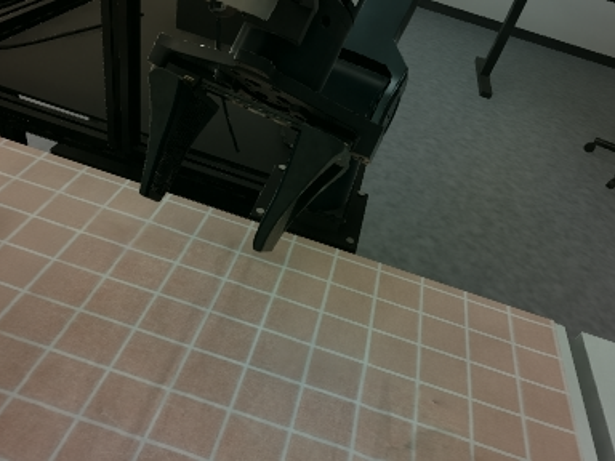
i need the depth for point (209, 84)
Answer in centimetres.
28.2 centimetres.
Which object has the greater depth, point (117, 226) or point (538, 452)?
Point (117, 226).
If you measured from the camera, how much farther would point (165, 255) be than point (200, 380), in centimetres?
8.4 centimetres.
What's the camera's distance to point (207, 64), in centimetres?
27.2 centimetres.
